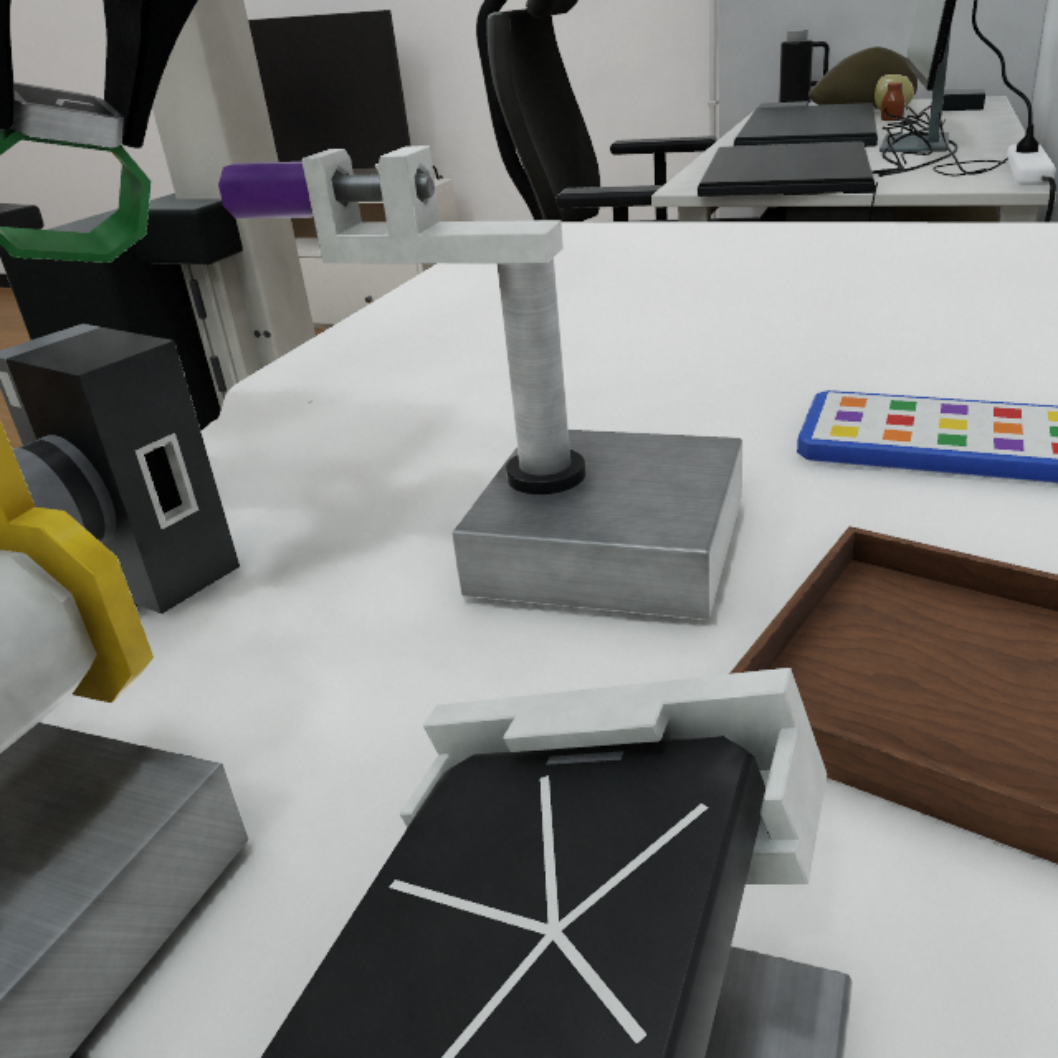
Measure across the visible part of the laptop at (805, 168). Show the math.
Physical span ≈ 26.6 cm
Edge pixels: (704, 172), (871, 166)
Span in pixels = √((871 - 704)² + (172 - 166)²) = 167 px
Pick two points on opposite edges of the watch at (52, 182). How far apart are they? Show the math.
Physical span ≈ 5.7 cm
Edge pixels: (47, 259), (60, 89)
Span in pixels = √((60 - 47)² + (259 - 89)²) = 170 px
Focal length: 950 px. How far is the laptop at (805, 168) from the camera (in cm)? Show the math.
Distance = focal length × physical span / span in pixels = 950 × 26.6 / 167 = 151.3 cm
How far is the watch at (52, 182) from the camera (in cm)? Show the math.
Distance = focal length × physical span / span in pixels = 950 × 5.7 / 170 = 31.9 cm
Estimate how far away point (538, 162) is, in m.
1.731
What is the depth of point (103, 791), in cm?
21.3
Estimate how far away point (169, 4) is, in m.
0.316
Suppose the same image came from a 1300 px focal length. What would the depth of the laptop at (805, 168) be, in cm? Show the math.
Distance = focal length × physical span / span in pixels = 1300 × 26.6 / 167 = 207.1 cm
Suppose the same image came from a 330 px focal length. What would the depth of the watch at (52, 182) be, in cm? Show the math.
Distance = focal length × physical span / span in pixels = 330 × 5.7 / 170 = 11.1 cm
